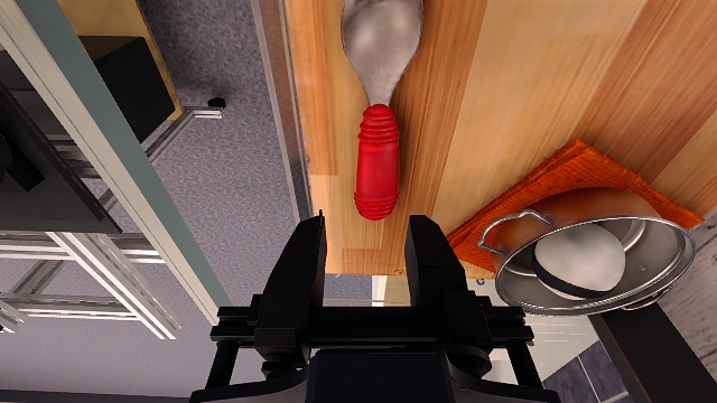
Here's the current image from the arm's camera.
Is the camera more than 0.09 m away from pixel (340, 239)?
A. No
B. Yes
B. Yes
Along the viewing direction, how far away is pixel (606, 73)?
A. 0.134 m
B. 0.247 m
A. 0.134 m
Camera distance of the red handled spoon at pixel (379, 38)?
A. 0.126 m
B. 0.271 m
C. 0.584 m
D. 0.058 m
A. 0.126 m
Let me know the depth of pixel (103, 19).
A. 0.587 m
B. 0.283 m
A. 0.587 m
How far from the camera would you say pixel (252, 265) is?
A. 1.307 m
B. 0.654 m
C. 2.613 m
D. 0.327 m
A. 1.307 m
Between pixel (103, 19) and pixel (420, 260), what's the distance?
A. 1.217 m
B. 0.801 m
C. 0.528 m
B. 0.801 m
